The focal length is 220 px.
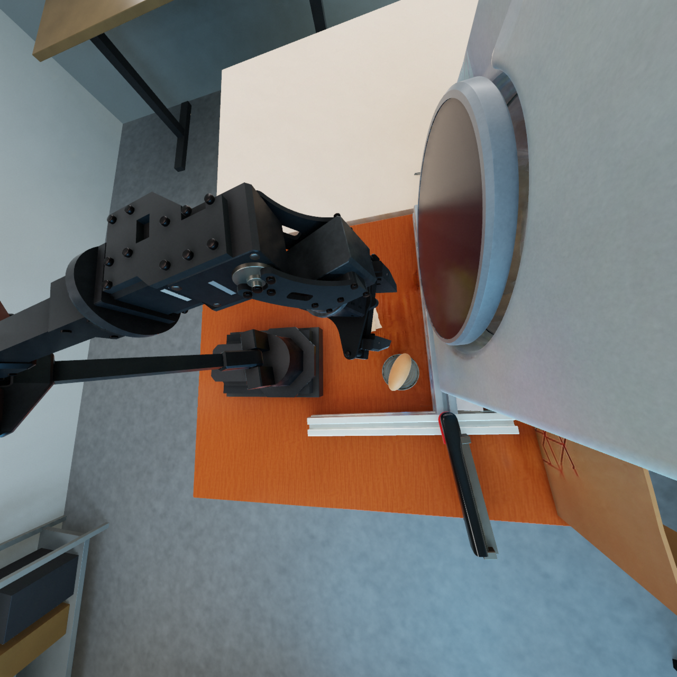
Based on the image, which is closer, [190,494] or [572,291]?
[572,291]

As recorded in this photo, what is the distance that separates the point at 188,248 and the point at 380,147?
2.330 feet

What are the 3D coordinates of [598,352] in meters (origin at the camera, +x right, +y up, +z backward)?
(0.122, -0.007, -0.101)

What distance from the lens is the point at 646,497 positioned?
9.33 inches

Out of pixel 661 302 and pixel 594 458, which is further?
pixel 594 458

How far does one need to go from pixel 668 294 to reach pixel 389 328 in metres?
0.420

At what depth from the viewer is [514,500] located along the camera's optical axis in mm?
400

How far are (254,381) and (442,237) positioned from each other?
0.345m

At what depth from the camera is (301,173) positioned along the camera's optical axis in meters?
0.625

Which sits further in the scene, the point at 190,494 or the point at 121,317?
the point at 190,494

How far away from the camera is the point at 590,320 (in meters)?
0.104

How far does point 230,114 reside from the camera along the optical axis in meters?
0.722

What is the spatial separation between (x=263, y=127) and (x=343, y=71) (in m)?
0.288

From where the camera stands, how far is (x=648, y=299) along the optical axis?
0.264 ft

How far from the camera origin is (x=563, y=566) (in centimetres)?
92.6

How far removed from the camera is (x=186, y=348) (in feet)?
4.956

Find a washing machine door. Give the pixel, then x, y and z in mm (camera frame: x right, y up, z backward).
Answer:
(454, 202), at (116, 136, -214)

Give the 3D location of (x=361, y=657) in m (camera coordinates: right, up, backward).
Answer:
(0.110, -1.532, -1.033)
